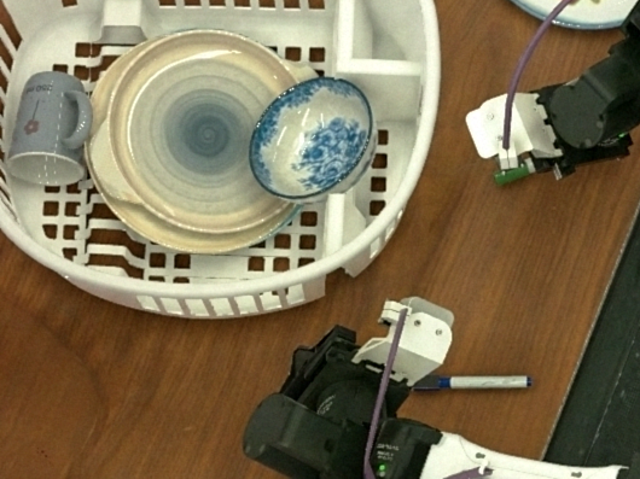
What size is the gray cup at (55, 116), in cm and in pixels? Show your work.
Actual size ≈ 10.1 cm
Edges: (42, 184), (64, 73)
Size in the image = √((64 - 42)² + (184 - 73)²) = 113 px
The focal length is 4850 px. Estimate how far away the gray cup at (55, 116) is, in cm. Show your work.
Depth = focal length × actual size / size in the image = 4850 × 10.1 / 113 = 433.5 cm
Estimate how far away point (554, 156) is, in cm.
414.6
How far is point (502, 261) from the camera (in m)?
4.261
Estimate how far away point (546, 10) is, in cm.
432.4
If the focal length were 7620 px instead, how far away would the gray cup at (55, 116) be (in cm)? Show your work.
Depth = focal length × actual size / size in the image = 7620 × 10.1 / 113 = 681.1 cm
